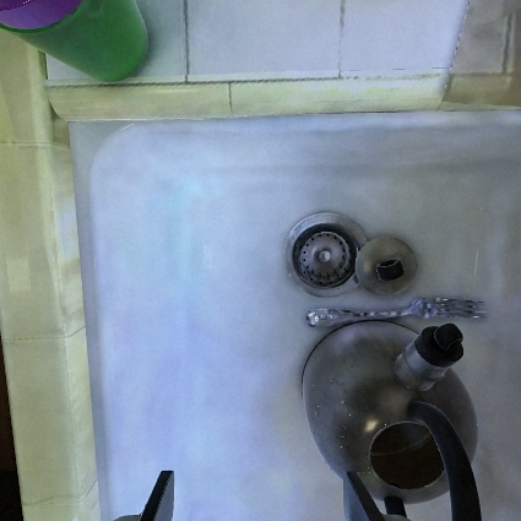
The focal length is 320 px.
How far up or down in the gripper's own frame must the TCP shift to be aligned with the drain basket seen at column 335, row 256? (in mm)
In the gripper's own frame, the vertical correction needed to align with the drain basket seen at column 335, row 256 is 134 mm up.
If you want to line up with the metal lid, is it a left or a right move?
To center on the metal lid, the arm must translate right.
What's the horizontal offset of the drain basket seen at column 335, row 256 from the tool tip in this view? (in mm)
The side offset from the fingertips to the drain basket works out to 118 mm to the right.
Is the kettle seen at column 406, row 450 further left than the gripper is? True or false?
False
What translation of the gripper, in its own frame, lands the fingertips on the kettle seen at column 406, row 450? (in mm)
The hand-frame displacement from the fingertips to the kettle seen at column 406, row 450 is 210 mm to the right, 126 mm down and 266 mm forward.
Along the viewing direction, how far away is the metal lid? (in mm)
The camera is separated from the metal lid by 371 mm.
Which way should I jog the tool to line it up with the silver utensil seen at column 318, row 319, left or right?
Relative to the end effector, the silver utensil seen at column 318, row 319 falls on the right.
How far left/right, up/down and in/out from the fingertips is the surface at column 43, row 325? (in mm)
The fingertips will meet the surface at column 43, row 325 after a gripper-frame move of 175 mm to the left, 67 mm up and 89 mm forward.
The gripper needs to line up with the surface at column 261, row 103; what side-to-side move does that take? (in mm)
The sideways correction needed to align the end effector with the surface at column 261, row 103 is 6 mm to the right.
